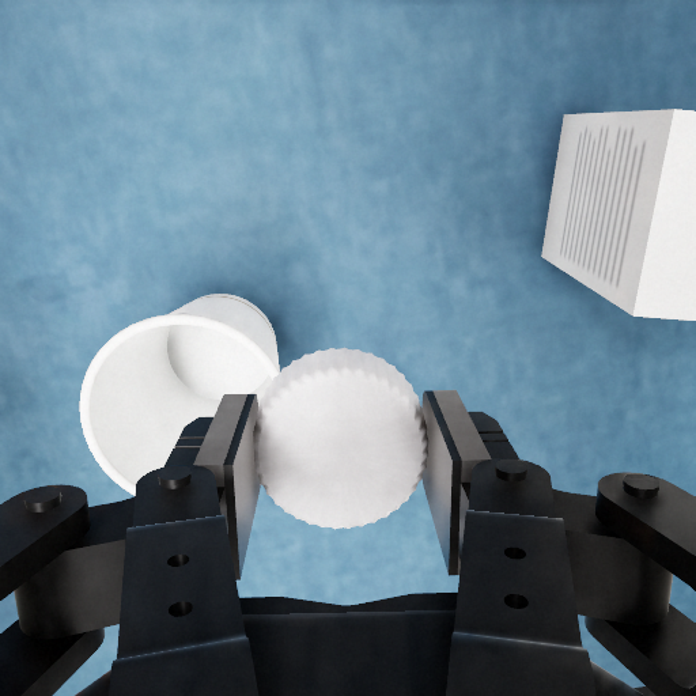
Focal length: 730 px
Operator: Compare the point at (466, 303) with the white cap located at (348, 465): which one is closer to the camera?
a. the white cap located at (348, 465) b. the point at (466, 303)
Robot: a. the white cap located at (348, 465)
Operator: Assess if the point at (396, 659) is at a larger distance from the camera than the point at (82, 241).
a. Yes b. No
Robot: b. No
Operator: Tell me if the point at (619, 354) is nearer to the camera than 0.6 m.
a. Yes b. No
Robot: a. Yes
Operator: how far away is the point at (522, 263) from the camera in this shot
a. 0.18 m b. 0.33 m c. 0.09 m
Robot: b. 0.33 m
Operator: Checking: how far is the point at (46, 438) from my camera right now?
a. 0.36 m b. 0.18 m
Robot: a. 0.36 m
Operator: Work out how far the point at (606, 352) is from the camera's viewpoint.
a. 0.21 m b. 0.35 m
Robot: b. 0.35 m
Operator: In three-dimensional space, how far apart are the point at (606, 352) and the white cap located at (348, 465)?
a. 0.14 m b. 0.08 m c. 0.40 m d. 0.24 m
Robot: d. 0.24 m
